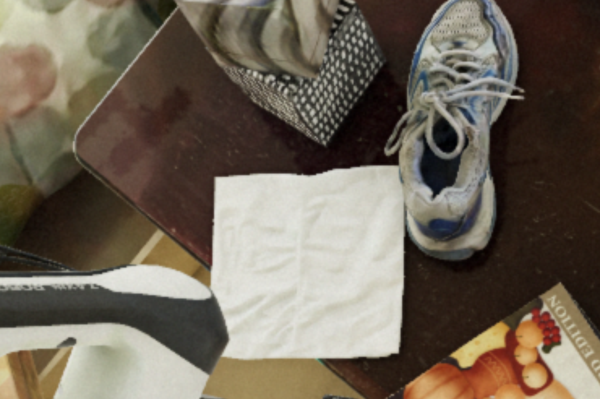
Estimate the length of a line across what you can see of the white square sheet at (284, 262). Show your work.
Actual size ≈ 20.7 cm
Opposite edges: (212, 264), (403, 261)
Size in the image = √((403 - 212)² + (264 - 261)²) = 191 px
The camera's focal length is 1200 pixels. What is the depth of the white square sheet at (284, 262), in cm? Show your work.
Depth = focal length × actual size / size in the image = 1200 × 20.7 / 191 = 130.1 cm
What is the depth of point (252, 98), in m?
1.302
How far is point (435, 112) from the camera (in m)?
1.148
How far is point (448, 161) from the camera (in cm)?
120.8
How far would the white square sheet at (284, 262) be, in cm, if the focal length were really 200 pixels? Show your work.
Depth = focal length × actual size / size in the image = 200 × 20.7 / 191 = 21.7 cm
